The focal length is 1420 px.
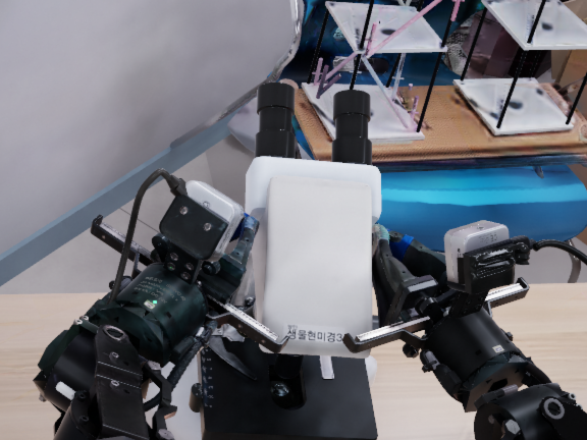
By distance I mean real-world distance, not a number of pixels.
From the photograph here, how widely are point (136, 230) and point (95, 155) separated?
19.9 centimetres

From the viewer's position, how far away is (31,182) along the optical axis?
2.338 meters

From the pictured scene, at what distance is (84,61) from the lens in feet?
7.409

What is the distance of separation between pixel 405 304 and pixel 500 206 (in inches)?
48.63

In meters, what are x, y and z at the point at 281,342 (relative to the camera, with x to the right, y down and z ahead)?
(-0.008, 0.086, 0.998)

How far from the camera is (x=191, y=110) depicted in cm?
267.4

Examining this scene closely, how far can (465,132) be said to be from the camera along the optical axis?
2.246 metres

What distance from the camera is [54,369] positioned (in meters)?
0.916

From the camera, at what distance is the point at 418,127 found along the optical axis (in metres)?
2.186

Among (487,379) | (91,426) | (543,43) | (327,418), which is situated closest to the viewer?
(91,426)

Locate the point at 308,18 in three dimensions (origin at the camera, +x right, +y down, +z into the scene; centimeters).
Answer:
(2.4, -32.9, 232.1)

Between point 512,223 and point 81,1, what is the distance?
748 millimetres

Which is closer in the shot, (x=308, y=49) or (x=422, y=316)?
(x=422, y=316)

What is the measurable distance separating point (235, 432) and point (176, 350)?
166mm

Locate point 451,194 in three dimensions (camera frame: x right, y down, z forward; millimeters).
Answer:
(250, -41, 2244)

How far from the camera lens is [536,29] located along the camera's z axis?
2.181 m

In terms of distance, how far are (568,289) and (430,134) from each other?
65.9 cm

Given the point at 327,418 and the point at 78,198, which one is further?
the point at 78,198

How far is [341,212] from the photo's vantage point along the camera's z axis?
1.076 meters

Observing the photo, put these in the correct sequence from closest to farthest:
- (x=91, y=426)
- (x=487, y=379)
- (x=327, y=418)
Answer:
1. (x=91, y=426)
2. (x=487, y=379)
3. (x=327, y=418)

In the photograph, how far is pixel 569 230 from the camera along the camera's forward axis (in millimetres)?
2240

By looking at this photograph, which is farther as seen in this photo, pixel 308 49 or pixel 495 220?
pixel 308 49

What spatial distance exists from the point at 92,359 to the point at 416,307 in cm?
25.4
